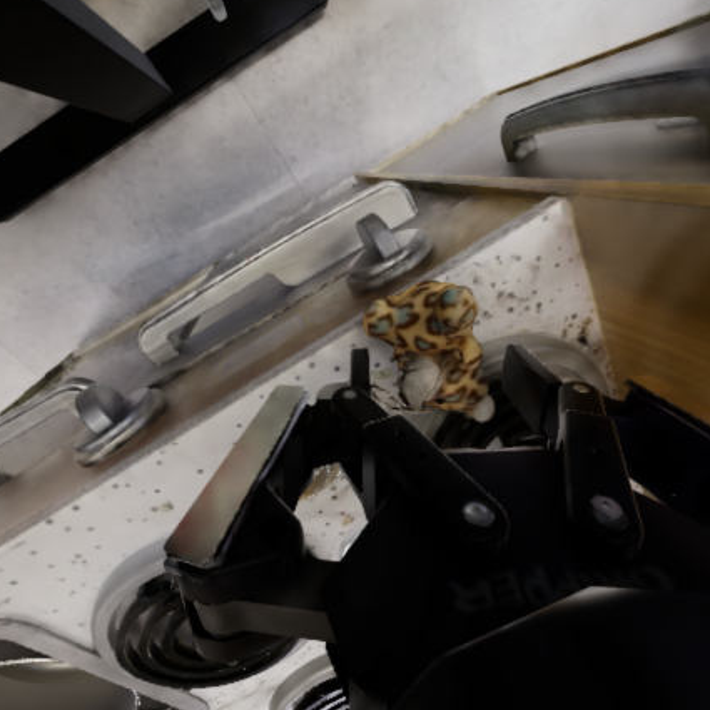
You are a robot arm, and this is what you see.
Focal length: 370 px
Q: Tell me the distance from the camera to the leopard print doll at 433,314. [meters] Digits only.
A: 0.146
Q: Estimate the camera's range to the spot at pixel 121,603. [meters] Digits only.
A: 0.217
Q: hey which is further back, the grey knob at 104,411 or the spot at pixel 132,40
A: spot at pixel 132,40
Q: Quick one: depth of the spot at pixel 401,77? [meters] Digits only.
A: 0.603
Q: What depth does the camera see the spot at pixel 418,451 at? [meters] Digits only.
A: 0.087
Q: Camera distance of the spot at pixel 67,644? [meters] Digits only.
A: 0.229
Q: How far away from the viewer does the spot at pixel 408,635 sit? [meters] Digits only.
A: 0.059
